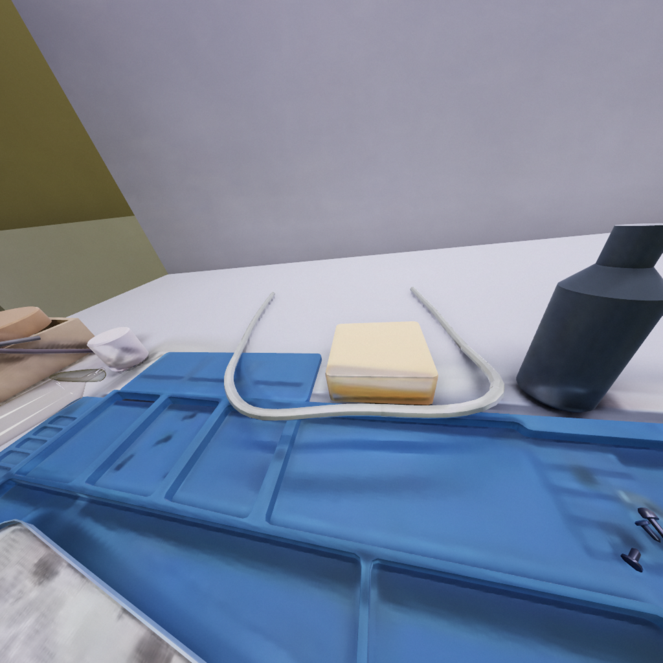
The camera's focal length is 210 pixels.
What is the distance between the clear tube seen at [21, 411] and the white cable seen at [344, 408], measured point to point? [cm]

approx. 16.5 centimeters

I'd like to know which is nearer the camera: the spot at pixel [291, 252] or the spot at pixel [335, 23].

the spot at pixel [335, 23]

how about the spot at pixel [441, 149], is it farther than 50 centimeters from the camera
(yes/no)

no

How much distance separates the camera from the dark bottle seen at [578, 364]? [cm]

approx. 7.6 centimeters

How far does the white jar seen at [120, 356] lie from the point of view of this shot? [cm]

approx. 14.7 centimeters

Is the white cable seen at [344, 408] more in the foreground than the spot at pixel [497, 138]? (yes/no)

yes

